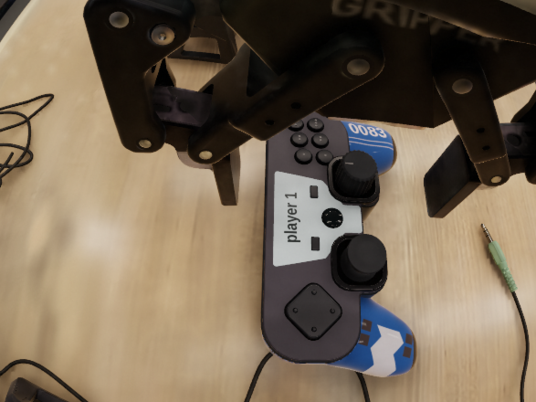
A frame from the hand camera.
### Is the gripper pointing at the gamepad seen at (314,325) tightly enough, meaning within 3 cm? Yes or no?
no

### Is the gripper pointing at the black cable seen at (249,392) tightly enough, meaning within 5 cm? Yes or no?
no

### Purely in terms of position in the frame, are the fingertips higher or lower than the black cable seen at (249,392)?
In the frame, the fingertips appear higher than the black cable seen at (249,392).

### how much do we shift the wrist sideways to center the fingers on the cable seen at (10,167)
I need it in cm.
That's 22.1 cm left.

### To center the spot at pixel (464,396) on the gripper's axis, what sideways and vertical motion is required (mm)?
It's 90 mm right and 98 mm down.

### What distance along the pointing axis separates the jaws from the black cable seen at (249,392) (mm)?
Something like 50 mm.

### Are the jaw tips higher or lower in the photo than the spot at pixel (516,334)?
The jaw tips are higher in the photo.

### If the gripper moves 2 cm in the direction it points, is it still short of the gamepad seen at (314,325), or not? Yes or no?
no

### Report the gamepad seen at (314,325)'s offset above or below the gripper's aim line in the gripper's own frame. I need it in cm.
You'd move 5.4 cm down.

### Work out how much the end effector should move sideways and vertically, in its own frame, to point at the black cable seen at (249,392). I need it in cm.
Move 3.9 cm left and 8.6 cm down.

